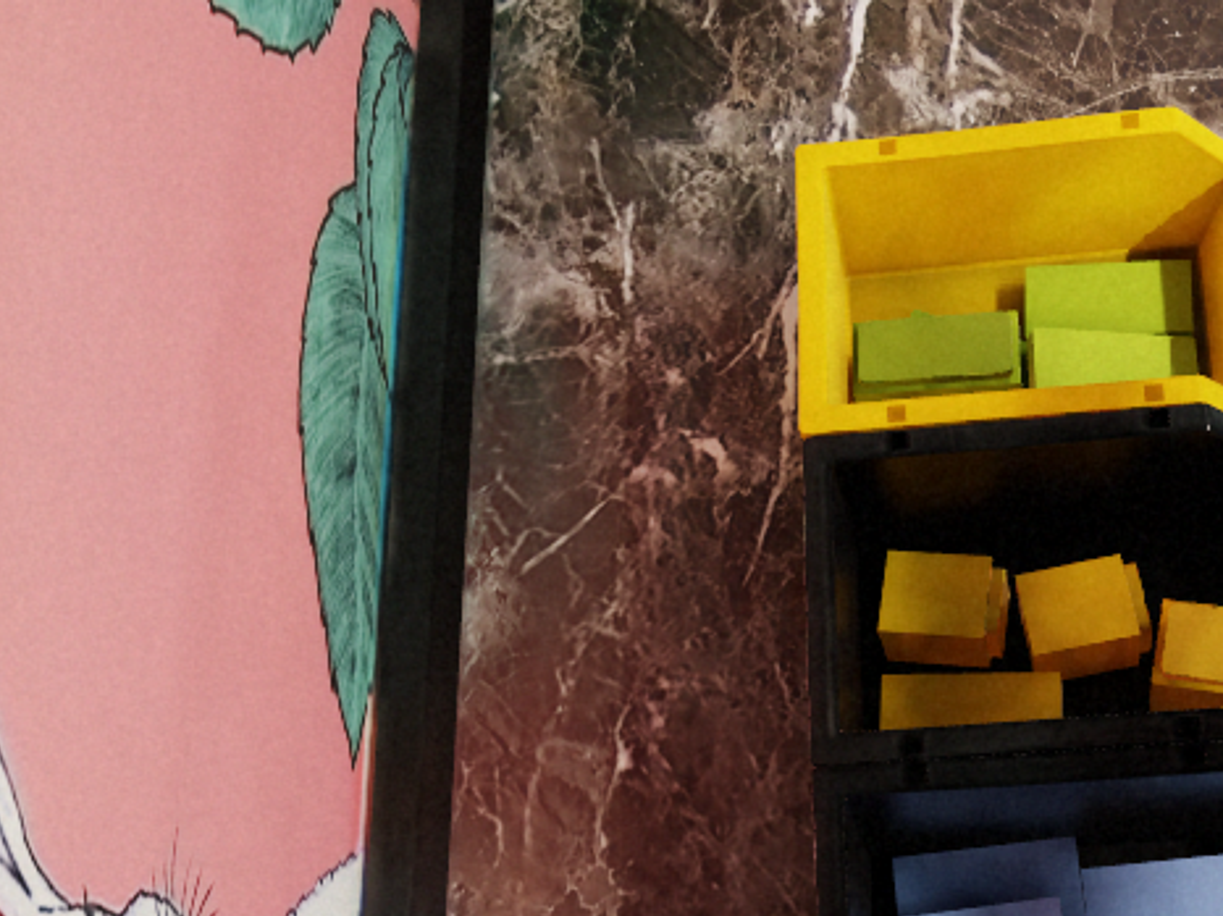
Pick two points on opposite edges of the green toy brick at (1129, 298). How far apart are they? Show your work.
Physical size ≈ 6.3 cm
Edges: (1026, 300), (1190, 297)
Size in the image = √((1190 - 1026)² + (300 - 297)²) = 164 px
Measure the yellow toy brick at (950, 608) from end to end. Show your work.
Physical size ≈ 4.7 cm
Edges: (882, 604), (1007, 613)
Size in the image = √((1007 - 882)² + (613 - 604)²) = 125 px
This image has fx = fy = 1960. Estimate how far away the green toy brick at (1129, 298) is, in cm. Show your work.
Distance from the camera = focal length × physical size / size in the image = 1960 × 6.3 / 164 = 75.3 cm
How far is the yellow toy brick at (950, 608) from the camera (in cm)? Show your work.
Distance from the camera = focal length × physical size / size in the image = 1960 × 4.7 / 125 = 73.7 cm
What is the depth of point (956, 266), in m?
0.785
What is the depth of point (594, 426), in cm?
78.7
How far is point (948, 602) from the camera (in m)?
0.700
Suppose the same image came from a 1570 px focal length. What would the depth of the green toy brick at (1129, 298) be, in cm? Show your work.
Distance from the camera = focal length × physical size / size in the image = 1570 × 6.3 / 164 = 60.3 cm
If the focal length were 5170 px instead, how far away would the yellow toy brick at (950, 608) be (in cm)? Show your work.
Distance from the camera = focal length × physical size / size in the image = 5170 × 4.7 / 125 = 194.4 cm
